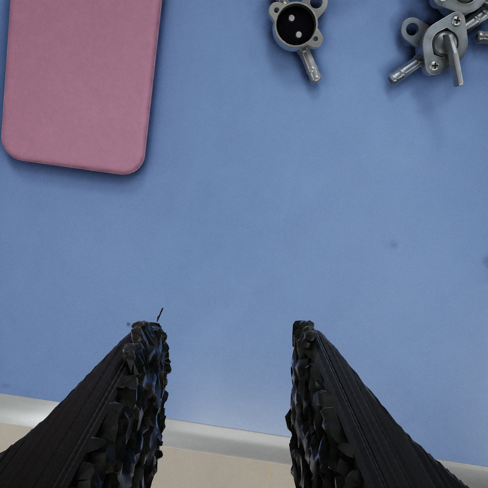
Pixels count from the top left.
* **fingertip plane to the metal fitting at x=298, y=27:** 21.5 centimeters
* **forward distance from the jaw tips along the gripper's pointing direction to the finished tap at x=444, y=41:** 20.6 centimeters
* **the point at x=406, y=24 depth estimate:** 27.9 centimeters
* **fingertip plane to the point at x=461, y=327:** 16.3 centimeters
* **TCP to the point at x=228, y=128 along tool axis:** 20.4 centimeters
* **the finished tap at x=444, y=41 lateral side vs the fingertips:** right
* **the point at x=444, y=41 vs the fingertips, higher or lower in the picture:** higher
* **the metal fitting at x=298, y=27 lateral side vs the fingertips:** right
